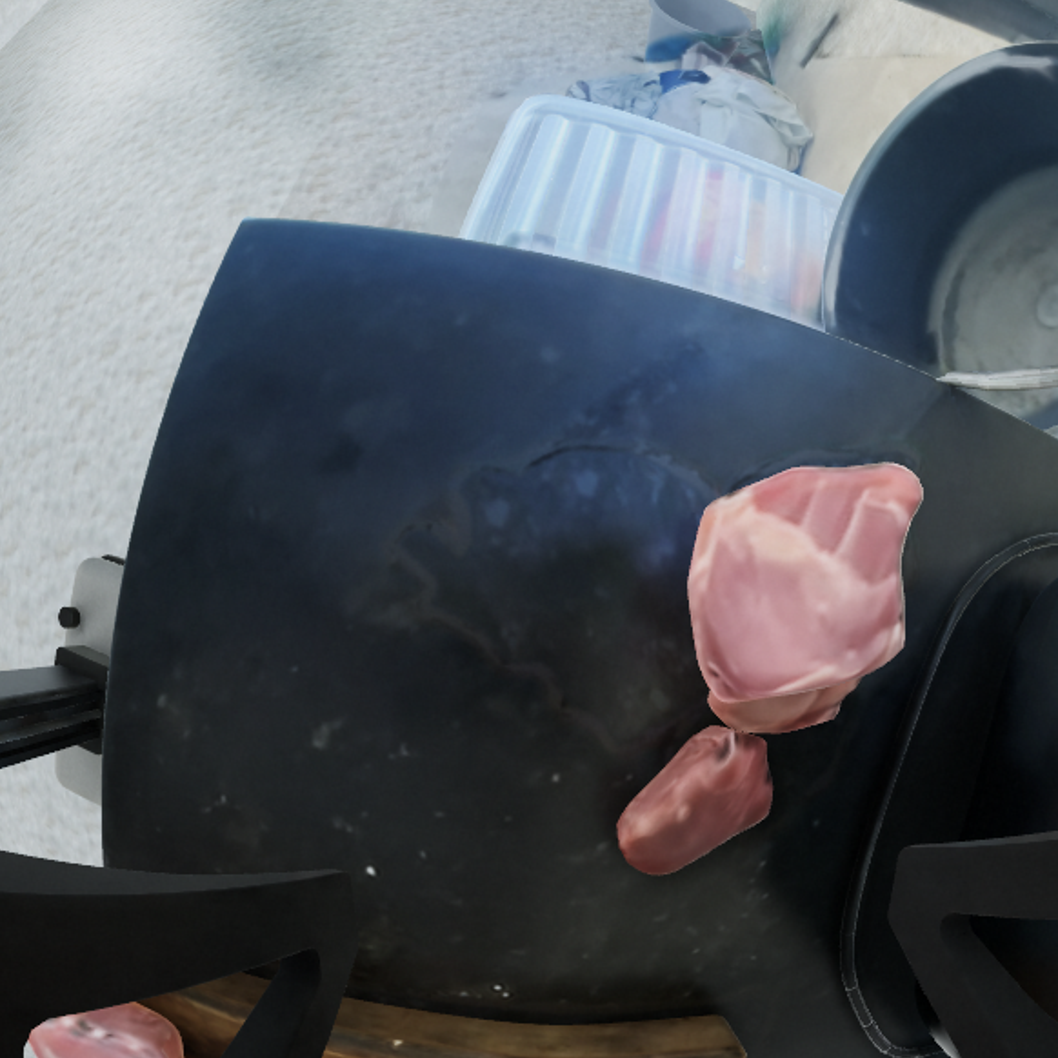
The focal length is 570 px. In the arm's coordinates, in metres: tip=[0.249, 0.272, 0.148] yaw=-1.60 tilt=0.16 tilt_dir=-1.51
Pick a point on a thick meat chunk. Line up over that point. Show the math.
Thick meat chunk: at (820, 606)
Where the gripper would land: (546, 750)
Error right in the image ≈ 0.061 m
Error up in the image ≈ 0.047 m
Image right, in the arm's axes = (cos(yaw), sin(yaw)) = (cos(-1.60), sin(-1.60)) = (-0.029, -1.000)
Image up, in the arm's axes = (-sin(yaw), cos(yaw)) = (1.000, -0.029)
Move = error right × image right + error up × image up = 0.061 × (-0.029, -1.000) + 0.047 × (1.000, -0.029) = (0.045, -0.062) m
New position = tip + move = (0.249, 0.272) + (0.045, -0.062) = (0.294, 0.210) m
Length of the move = √(0.045² + (-0.062)²) = 0.077 m
Already lined up (within 0.02 m)? 0.077 ≥ 0.02, so no
